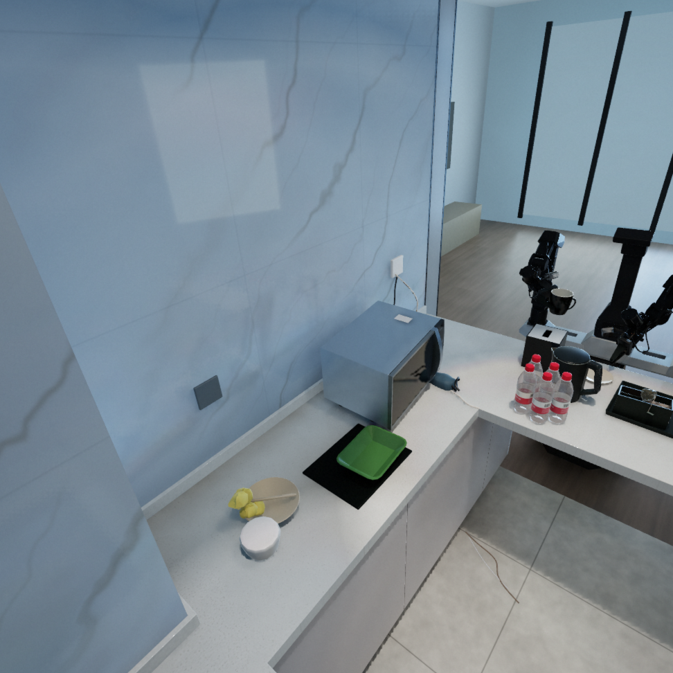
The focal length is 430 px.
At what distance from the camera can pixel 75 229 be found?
94.8 centimetres

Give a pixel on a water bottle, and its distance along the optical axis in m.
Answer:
[555, 408], 1.514 m

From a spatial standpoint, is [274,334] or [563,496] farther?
[563,496]

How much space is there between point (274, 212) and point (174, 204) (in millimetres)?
341

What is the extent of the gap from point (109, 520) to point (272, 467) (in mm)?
710

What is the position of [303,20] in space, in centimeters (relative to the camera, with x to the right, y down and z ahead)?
(-9.3, -89.8, 124.5)

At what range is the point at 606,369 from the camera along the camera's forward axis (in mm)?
1810

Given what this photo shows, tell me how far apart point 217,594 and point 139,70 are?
124.7cm

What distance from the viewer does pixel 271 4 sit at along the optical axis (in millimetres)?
1155

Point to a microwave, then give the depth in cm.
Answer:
(411, 343), 154.9 cm

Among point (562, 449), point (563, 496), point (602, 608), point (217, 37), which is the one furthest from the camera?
point (563, 496)

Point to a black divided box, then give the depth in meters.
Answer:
[624,407], 1.530 meters

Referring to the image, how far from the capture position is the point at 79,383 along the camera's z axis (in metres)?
0.67

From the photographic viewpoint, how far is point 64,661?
78.5cm

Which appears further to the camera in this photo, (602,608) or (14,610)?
(602,608)

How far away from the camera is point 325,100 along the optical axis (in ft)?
4.57

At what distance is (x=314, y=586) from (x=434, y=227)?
168.9cm

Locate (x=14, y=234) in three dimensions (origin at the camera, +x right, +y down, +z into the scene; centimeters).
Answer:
(-40.7, -12.9, 55.3)

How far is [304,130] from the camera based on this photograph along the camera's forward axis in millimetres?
1360

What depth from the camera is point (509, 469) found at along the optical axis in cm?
237.7
